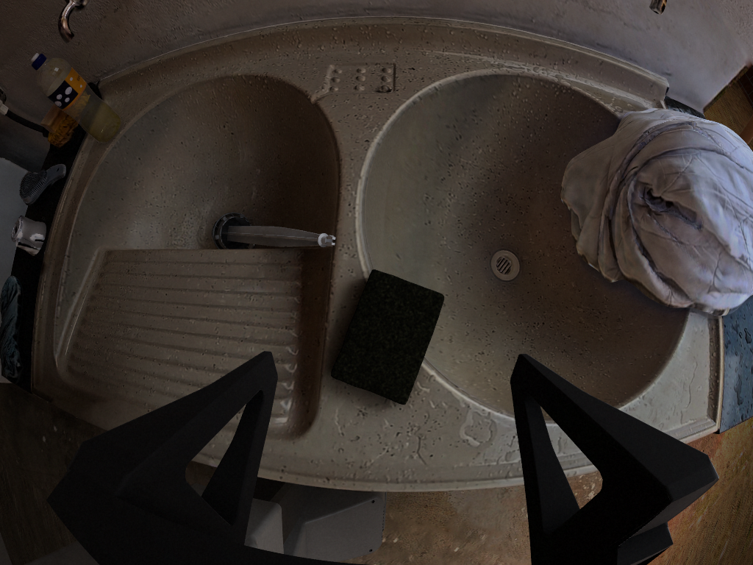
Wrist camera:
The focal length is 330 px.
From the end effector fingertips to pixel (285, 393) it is 26 centimetres.
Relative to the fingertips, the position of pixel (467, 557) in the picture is lower.
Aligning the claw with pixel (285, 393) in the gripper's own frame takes 11 centimetres left and 18 centimetres down.
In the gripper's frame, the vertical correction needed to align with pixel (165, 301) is 13 centimetres down.
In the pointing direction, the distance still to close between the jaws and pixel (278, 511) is 8 centimetres.
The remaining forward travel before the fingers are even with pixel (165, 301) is 22 centimetres.
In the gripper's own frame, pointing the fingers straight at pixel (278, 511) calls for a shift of 16 centimetres left and 41 centimetres down.
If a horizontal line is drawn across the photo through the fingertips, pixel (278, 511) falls below it.
